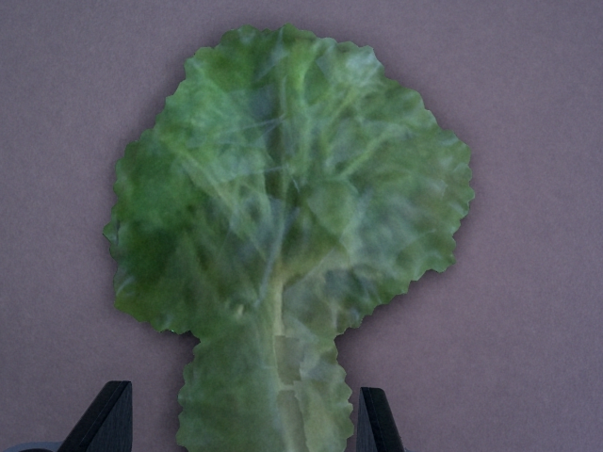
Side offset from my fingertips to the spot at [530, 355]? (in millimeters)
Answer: 97 mm to the right, roughly.
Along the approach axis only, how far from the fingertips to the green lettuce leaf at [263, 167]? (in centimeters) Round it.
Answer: 4 cm in the pointing direction.
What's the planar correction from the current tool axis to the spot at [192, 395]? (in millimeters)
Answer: To center the spot at [192, 395] on the tool axis, the gripper moves 20 mm to the left and 11 mm down.
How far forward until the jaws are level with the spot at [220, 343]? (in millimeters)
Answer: Around 33 mm forward.
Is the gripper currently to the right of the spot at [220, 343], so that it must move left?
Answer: Yes
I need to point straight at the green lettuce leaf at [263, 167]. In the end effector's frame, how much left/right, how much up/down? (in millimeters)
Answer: You'd move 3 mm to the right and 64 mm up.
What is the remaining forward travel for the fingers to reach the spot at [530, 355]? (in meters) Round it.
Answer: Approx. 0.05 m.
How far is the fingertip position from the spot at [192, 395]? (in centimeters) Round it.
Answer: It's 4 cm.
